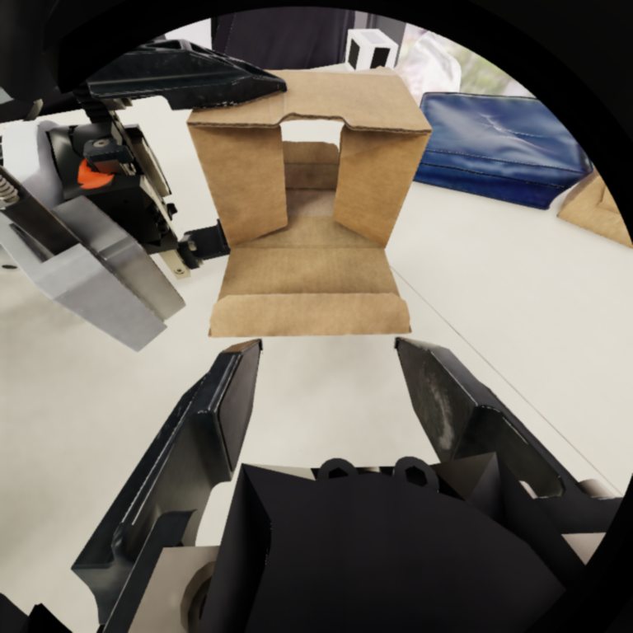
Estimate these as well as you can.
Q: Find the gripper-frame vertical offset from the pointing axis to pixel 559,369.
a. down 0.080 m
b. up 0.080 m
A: a
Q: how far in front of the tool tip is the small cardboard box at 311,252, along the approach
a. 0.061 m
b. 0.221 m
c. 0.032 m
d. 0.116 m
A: a
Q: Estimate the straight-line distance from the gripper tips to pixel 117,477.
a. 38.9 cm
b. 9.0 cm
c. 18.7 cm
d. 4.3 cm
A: c
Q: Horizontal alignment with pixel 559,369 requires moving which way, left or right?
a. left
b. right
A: b
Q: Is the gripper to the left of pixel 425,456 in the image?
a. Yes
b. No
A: a
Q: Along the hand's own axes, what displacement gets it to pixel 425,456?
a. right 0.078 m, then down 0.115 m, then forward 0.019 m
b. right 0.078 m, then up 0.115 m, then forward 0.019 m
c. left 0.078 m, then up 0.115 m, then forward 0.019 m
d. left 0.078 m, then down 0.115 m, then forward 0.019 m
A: a
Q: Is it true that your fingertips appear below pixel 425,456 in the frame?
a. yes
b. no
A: b
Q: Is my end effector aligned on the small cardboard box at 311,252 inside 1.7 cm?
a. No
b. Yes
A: a
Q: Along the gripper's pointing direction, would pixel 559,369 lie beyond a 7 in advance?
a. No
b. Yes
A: a
